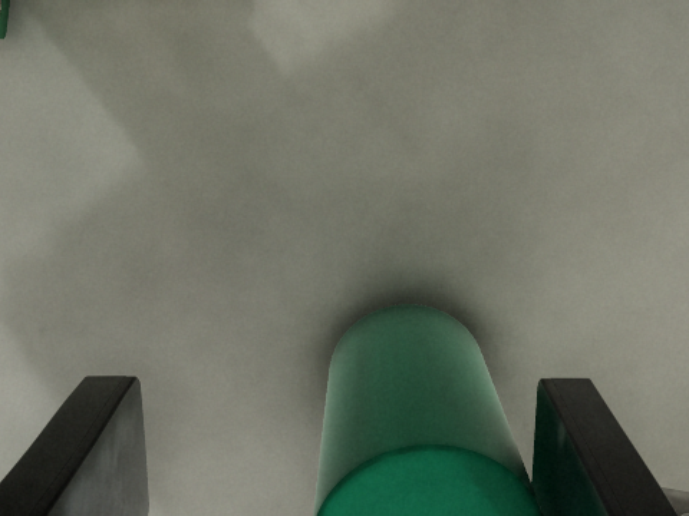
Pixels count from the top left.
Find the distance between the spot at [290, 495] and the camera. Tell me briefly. That's 173 mm.
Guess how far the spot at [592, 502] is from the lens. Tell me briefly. Roughly 91 mm from the viewpoint.
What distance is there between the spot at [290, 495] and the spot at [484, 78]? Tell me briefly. Straight line: 87 mm.
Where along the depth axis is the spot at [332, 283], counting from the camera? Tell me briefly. About 163 mm from the camera.
